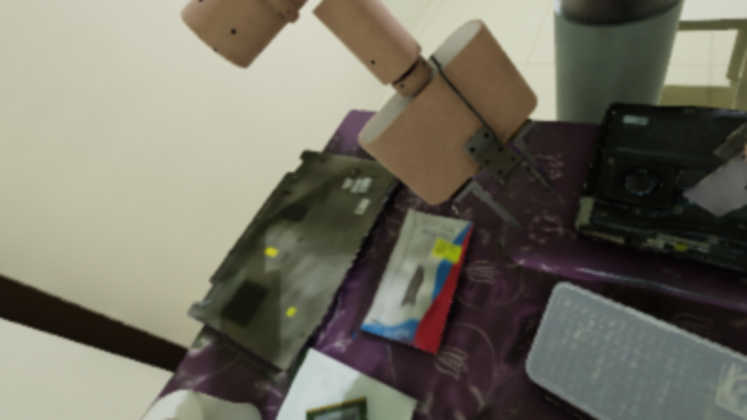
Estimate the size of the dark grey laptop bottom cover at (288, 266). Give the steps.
Actual size ≈ 31.3 cm
Edge pixels: (238, 342), (360, 159)
Apparent size = √((360 − 238)² + (342 − 159)²) = 220 px
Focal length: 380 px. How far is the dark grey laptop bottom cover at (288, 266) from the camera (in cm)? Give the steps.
Distance from the camera = focal length × actual size ÷ apparent size = 380 × 31.3 ÷ 220 = 54.1 cm
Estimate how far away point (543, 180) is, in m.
0.39
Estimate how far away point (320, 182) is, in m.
0.63
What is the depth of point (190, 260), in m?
1.28
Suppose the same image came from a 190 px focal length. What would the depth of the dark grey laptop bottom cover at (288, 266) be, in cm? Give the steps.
Distance from the camera = focal length × actual size ÷ apparent size = 190 × 31.3 ÷ 220 = 27.0 cm
